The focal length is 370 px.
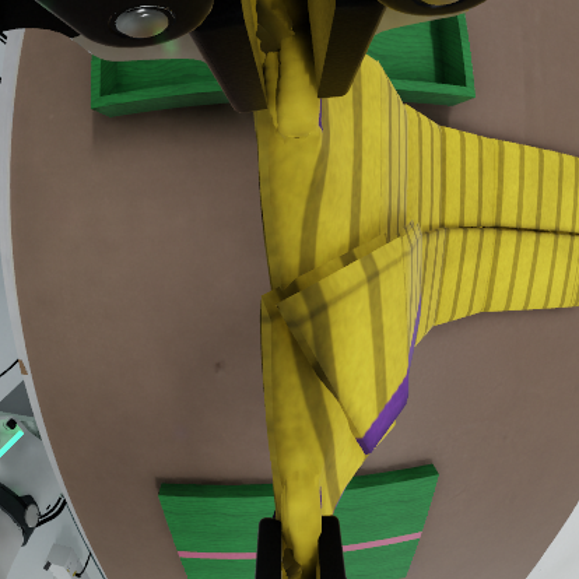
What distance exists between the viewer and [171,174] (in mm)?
278

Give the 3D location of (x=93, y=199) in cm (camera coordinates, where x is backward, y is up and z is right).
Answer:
(-27.8, 7.4, -16.5)

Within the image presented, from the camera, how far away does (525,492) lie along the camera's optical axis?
423mm

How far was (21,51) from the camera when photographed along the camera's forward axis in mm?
232

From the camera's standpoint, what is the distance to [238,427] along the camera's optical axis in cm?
34.4

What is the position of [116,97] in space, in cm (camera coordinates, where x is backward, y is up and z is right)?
(-22.3, 13.6, -12.4)

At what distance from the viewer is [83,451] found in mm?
343

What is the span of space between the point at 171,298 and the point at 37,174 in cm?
16.8

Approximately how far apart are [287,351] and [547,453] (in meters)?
0.53

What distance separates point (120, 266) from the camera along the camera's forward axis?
295 mm

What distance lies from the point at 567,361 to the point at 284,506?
438 millimetres

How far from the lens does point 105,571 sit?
1.340 feet

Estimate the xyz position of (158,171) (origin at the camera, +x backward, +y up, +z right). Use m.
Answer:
(-0.277, 0.094, -0.105)

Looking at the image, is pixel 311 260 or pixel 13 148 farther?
pixel 13 148

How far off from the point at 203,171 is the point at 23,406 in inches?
21.47

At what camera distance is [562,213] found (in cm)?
30.3

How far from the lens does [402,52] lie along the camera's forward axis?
259 mm

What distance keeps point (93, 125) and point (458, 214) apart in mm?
309

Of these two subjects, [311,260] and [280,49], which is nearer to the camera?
[280,49]

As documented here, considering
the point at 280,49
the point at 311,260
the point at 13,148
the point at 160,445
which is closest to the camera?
the point at 280,49

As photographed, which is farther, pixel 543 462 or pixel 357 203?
pixel 543 462

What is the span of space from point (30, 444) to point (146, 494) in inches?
9.16

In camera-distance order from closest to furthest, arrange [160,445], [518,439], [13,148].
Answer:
1. [13,148]
2. [160,445]
3. [518,439]
